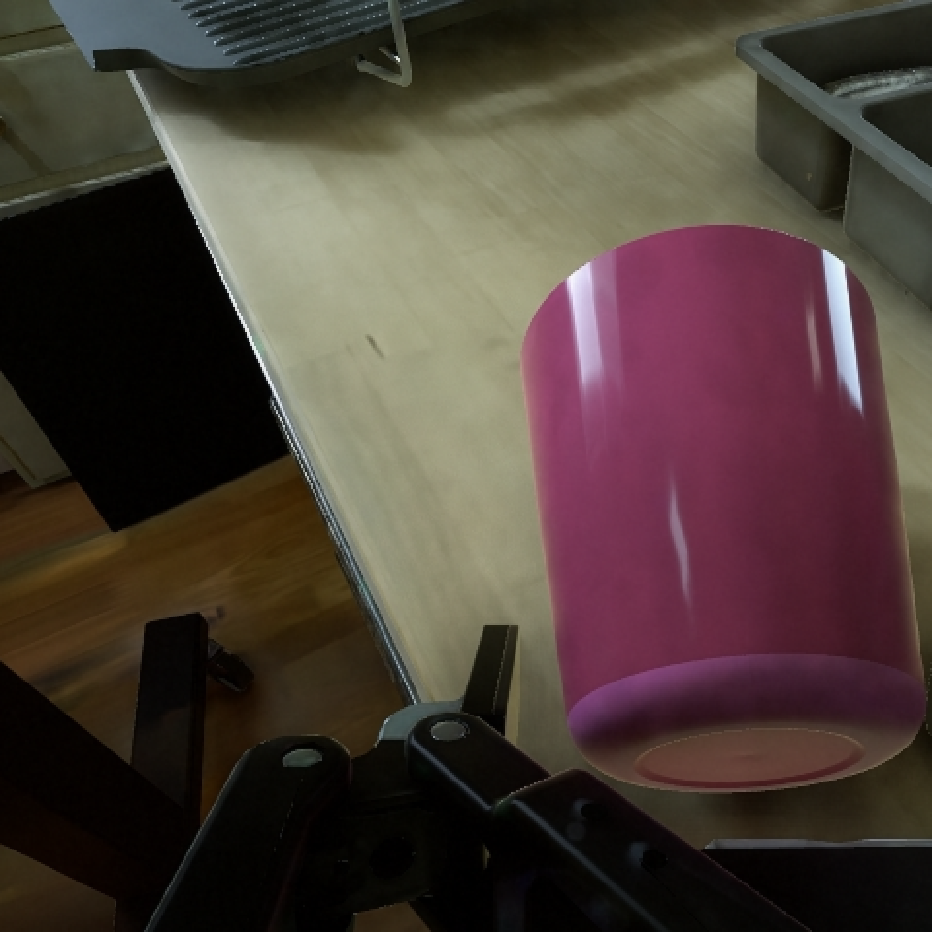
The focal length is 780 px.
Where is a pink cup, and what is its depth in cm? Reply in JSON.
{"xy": [659, 428], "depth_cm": 12.5}
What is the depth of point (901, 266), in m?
0.246
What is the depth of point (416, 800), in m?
0.103
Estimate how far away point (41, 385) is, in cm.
112.2
